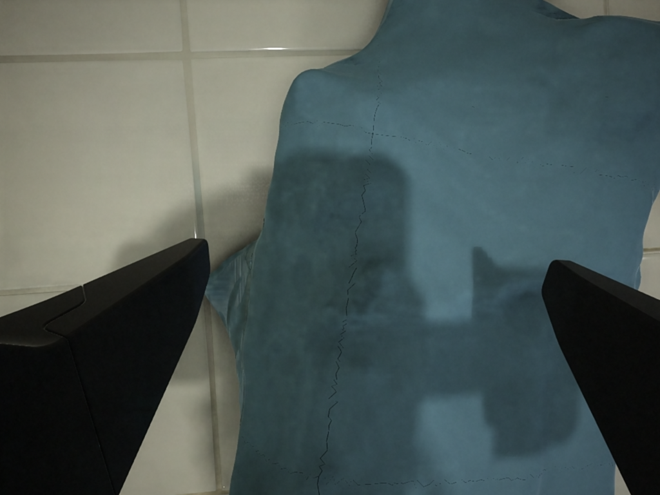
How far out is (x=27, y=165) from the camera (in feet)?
0.69

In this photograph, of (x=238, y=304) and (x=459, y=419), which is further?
(x=238, y=304)

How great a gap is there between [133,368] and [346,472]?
9.3 cm

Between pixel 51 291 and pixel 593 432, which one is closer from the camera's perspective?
pixel 593 432

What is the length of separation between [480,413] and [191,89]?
19.5 centimetres

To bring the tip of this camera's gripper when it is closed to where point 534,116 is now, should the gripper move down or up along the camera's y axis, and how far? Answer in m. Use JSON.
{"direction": "up", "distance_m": 0.058}

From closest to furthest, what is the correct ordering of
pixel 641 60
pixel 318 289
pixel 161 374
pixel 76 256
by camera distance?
pixel 161 374 < pixel 318 289 < pixel 641 60 < pixel 76 256

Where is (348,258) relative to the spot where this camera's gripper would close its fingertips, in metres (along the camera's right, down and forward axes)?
(-0.006, -0.002, 0.041)

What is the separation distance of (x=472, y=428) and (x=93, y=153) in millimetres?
208

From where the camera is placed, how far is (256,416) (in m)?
0.16

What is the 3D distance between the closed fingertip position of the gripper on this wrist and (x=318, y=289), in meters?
0.04

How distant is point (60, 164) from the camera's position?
0.691 ft

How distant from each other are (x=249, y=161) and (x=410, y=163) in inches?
3.59

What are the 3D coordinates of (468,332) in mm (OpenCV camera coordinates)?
(51, 32, 161)

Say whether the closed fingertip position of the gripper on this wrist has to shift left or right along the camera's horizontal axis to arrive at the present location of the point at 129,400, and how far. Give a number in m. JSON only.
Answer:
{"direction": "left", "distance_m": 0.048}

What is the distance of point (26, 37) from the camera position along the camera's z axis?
0.21 metres

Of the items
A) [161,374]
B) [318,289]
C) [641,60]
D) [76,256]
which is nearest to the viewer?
[161,374]

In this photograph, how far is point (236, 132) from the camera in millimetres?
218

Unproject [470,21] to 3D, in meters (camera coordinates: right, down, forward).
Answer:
(0.062, -0.100, 0.191)

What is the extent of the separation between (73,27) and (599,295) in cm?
24.5

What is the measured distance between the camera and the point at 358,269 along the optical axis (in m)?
0.15

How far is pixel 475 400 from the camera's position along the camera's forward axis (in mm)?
158

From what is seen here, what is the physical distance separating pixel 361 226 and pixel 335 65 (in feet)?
0.23

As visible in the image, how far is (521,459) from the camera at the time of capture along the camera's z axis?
16.2cm

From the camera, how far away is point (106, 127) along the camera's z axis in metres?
0.21

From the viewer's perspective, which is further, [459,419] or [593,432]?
[593,432]

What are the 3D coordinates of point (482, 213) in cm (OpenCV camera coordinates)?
(6.0, -1.3, 17.0)
